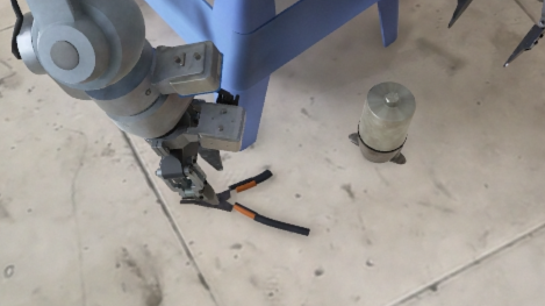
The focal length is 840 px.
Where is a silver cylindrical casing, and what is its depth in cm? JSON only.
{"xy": [384, 112], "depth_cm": 95.7}
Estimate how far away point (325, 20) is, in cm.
98.9
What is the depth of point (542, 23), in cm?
96.5
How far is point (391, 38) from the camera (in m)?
1.135
